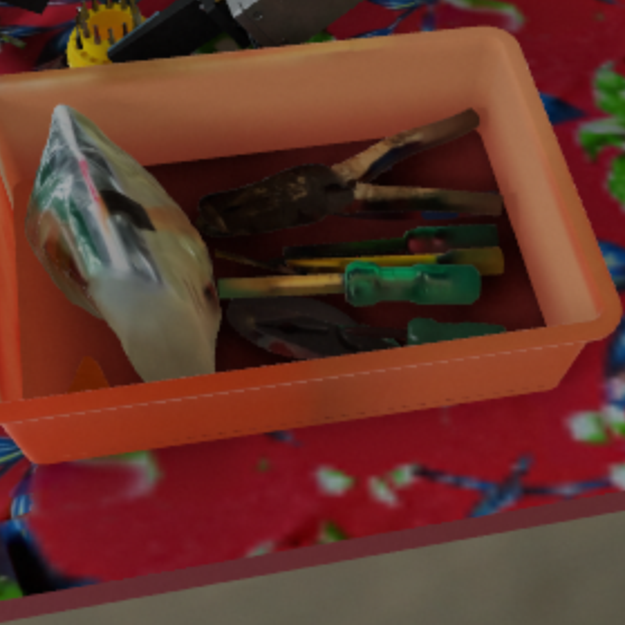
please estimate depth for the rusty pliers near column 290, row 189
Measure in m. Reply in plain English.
The rusty pliers near column 290, row 189 is at a depth of 0.654 meters.
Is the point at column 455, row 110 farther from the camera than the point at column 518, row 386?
yes
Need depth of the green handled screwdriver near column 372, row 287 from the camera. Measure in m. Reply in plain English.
Seen from the camera, the green handled screwdriver near column 372, row 287 lies at a depth of 0.614 meters.
